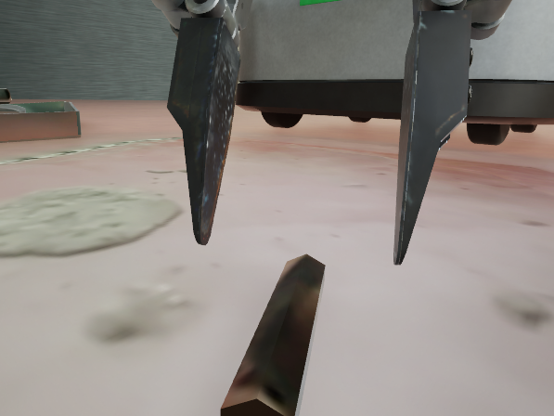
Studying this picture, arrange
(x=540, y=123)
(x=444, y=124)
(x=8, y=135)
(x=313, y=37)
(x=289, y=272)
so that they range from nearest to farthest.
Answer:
1. (x=444, y=124)
2. (x=289, y=272)
3. (x=8, y=135)
4. (x=540, y=123)
5. (x=313, y=37)

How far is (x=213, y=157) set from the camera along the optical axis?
0.363 feet

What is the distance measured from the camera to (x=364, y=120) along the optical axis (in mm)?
1108

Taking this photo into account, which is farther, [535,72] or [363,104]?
[363,104]

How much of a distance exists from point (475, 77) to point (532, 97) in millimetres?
71

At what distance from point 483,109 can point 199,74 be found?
0.52 m

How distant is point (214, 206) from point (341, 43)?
22.43 inches

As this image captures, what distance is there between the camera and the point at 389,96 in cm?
58.6

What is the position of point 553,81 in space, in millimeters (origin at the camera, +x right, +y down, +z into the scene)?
(344, -158, 532)

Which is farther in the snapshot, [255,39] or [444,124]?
[255,39]

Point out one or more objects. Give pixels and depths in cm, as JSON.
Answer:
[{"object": "dark hexagonal rod", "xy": [277, 394], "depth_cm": 7.6}]

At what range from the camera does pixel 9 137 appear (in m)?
0.52

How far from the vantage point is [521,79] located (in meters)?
0.52

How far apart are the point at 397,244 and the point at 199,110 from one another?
0.06 m

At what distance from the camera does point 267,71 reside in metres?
0.70

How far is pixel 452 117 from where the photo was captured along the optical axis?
9.4 cm

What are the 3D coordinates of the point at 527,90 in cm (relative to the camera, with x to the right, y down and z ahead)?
(30.6, -14.4, 52.1)

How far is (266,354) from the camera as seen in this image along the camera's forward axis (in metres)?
0.09
